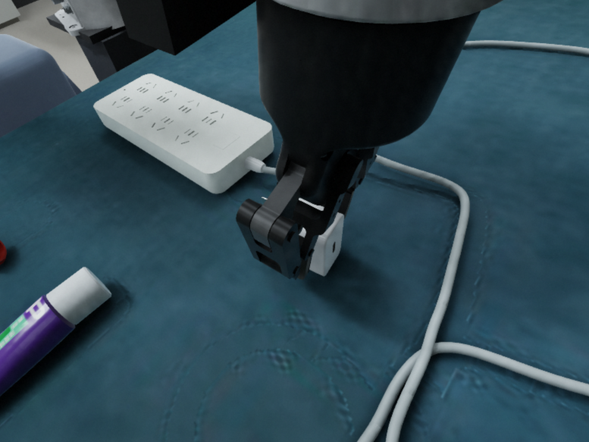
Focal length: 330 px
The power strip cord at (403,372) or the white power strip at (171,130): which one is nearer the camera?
The power strip cord
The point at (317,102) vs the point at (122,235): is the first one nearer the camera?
Yes
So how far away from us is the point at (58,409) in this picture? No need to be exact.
0.20 meters
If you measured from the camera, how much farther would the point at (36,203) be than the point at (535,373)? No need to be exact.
0.13 meters
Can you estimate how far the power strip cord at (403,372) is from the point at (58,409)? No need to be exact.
0.23 meters
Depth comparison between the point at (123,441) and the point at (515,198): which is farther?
The point at (515,198)
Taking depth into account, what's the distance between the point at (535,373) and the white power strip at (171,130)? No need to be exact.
0.36 meters
